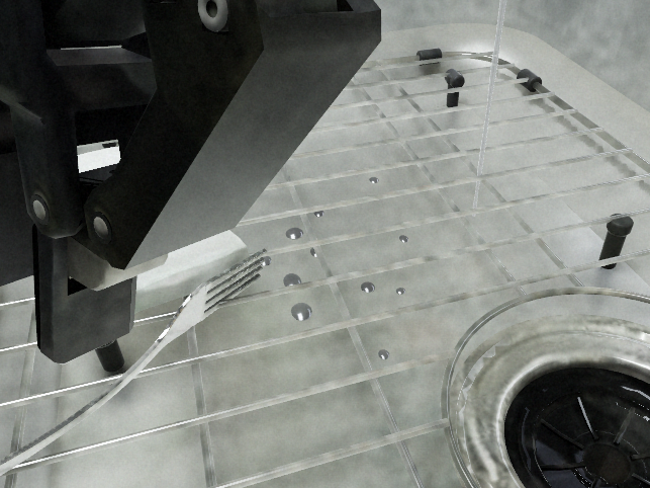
The distance from the camera to pixel <501, 211> is 33.2 cm.
For the fork near <184, 318> versus pixel <329, 191>, the deeper object is pixel <329, 191>.
The range from the camera to pixel <475, 359> is 24.8 cm.
Pixel <255, 247> lies at roughly 31.2 cm from the camera.
Relative to the camera, pixel <326, 293> sits at a depth of 28.3 cm.
